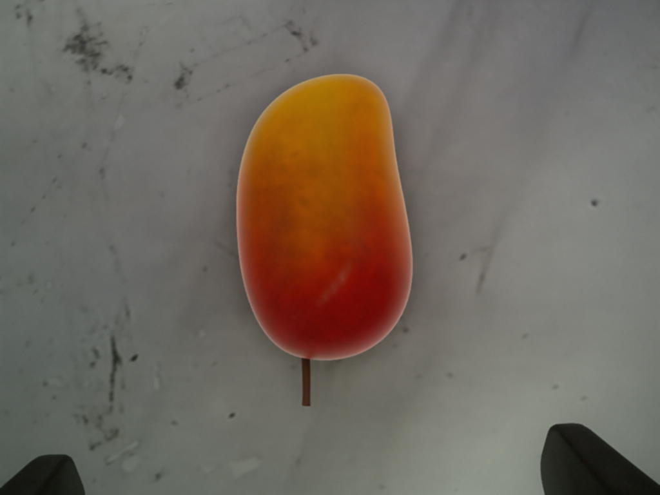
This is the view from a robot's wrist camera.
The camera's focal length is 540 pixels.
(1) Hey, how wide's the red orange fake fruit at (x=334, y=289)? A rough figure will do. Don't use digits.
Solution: five centimetres
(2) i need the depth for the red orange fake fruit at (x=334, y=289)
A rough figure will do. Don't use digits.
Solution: thirteen centimetres
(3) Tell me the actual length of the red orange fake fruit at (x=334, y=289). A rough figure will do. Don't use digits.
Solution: seven centimetres
